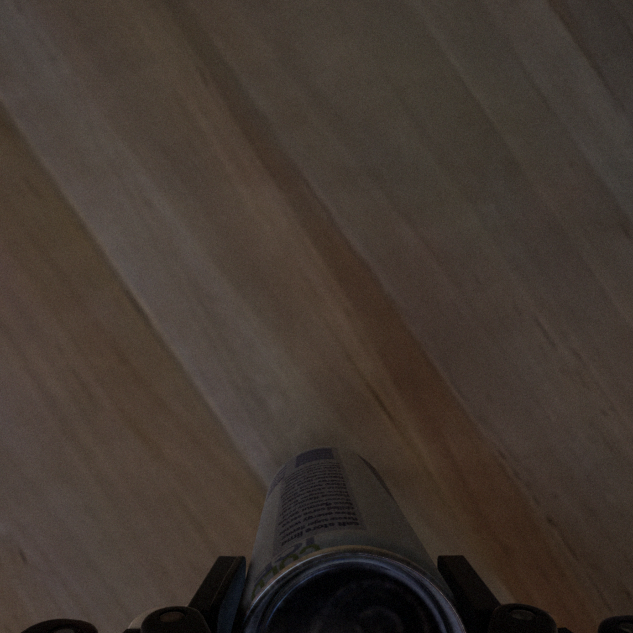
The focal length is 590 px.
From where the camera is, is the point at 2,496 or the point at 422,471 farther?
the point at 422,471

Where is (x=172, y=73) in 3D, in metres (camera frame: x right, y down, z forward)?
(-0.070, -0.118, 0.286)

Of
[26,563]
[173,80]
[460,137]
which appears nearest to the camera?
[26,563]

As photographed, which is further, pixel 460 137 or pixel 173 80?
pixel 460 137

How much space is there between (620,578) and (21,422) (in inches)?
11.82

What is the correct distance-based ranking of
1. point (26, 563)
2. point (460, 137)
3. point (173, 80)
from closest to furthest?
1. point (26, 563)
2. point (173, 80)
3. point (460, 137)

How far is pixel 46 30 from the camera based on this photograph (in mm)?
278

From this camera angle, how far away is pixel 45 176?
10.74 inches

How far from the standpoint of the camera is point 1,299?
0.266m

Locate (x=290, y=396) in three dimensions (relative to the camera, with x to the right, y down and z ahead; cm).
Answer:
(-1.2, 3.8, 28.3)

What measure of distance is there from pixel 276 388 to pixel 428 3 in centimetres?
21.7

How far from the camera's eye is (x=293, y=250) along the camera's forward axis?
11.39 inches

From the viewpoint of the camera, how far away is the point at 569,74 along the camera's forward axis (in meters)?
0.322

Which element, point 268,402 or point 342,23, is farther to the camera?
point 342,23

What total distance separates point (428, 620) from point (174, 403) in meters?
0.175

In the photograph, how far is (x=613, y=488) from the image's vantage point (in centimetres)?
30.7

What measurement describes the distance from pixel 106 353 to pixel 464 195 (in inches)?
7.61

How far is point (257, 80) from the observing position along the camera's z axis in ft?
0.961

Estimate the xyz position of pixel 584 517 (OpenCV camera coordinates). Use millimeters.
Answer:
(135, 102, 303)

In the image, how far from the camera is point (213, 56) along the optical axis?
0.290 meters

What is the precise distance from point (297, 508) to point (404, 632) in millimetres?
44

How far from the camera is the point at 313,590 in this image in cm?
12.5
